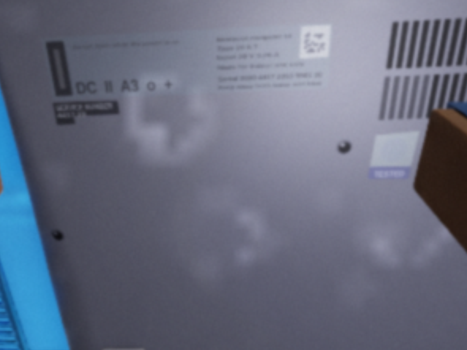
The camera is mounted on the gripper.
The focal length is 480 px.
Give me the side offset to the spot at (178,206), measured from the fingertips.
-> 0.010 m to the left.
Give me the side offset to the spot at (399,238), measured from the fingertips.
a) 0.097 m to the right
b) 0.097 m to the left
-> a
From the fingertips, how far forward (along the gripper axis) is the spot at (178,206)?
a) 0.118 m
b) 0.212 m
c) 0.378 m
-> a
